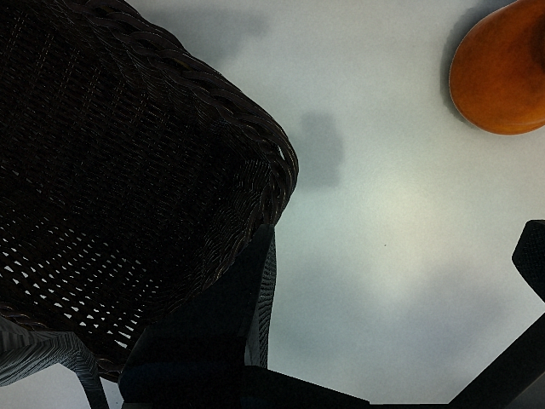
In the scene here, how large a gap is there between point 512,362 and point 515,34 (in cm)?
30.9

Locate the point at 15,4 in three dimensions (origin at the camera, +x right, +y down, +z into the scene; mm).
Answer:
(-187, -146, 225)

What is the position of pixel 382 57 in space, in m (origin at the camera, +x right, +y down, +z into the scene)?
(0.088, -0.116, 0.235)

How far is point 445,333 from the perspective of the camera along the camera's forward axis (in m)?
0.286

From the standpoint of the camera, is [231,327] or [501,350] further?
[501,350]

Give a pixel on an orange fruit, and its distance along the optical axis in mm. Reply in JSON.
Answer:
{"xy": [523, 83], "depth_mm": 190}

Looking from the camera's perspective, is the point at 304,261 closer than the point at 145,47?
No

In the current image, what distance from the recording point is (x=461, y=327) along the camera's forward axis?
0.284 m

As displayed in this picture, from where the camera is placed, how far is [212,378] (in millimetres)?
54

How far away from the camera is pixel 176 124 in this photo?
9.36 inches

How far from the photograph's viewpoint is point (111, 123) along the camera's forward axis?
0.781 feet

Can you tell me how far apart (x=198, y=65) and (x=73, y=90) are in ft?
0.490

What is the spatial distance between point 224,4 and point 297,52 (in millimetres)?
66

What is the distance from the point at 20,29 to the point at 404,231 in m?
0.346

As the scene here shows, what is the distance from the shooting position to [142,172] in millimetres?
249

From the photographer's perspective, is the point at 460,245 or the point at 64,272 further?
the point at 460,245

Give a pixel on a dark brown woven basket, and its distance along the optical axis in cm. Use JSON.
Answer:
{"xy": [199, 111], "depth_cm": 19.6}

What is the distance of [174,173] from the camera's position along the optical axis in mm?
244

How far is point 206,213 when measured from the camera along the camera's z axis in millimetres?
254
